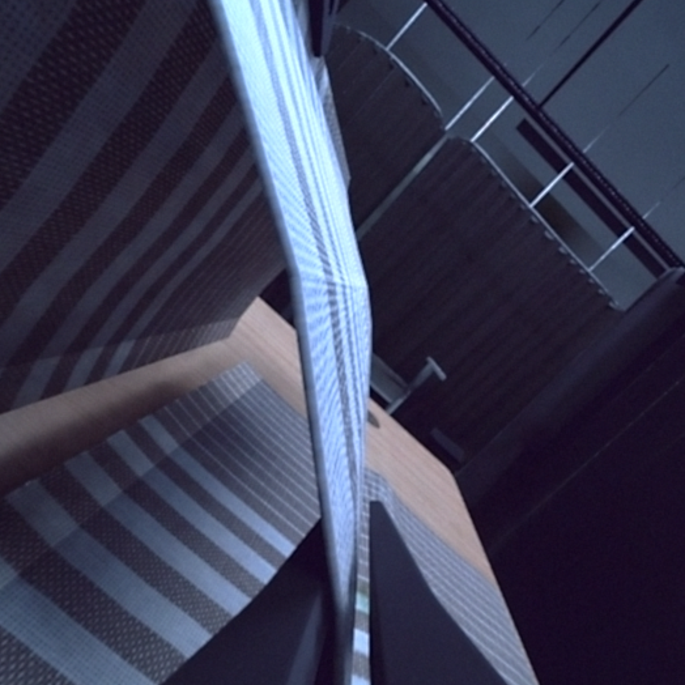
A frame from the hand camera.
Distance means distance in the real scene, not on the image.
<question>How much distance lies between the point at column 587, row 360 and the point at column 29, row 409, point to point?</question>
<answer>186 cm</answer>
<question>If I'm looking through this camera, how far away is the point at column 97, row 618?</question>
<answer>14 cm</answer>
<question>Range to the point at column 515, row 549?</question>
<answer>129 cm</answer>
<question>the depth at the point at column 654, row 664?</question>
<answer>85 cm</answer>
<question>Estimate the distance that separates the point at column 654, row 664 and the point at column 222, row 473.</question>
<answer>151 cm</answer>
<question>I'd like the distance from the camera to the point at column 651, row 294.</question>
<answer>125 cm</answer>
